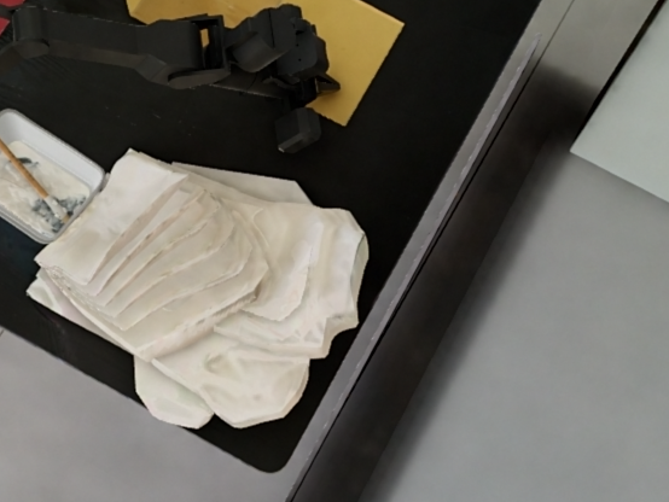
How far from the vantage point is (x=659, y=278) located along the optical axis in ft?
7.92

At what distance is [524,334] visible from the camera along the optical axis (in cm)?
236.6

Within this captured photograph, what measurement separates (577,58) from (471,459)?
2.710 feet

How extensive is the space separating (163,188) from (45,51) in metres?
0.22

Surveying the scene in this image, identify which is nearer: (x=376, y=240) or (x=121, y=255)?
(x=121, y=255)

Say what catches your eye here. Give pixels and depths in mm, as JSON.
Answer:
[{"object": "brush", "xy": [62, 216], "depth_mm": 1602}]

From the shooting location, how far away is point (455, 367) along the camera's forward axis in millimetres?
2340

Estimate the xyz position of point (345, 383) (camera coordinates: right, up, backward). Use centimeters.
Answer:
(2.1, -23.7, -232.0)

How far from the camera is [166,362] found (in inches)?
58.73

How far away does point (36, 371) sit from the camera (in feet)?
7.52

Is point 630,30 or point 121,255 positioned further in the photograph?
point 630,30

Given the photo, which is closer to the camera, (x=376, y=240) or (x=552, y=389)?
(x=376, y=240)

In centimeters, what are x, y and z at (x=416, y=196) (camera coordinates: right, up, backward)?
(10.5, 7.1, -165.3)

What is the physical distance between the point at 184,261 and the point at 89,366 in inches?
7.74

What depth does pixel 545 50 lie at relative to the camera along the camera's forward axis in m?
2.54

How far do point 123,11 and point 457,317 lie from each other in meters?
0.95

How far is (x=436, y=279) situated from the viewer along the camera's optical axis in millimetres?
2386

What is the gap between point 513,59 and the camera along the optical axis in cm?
252.8
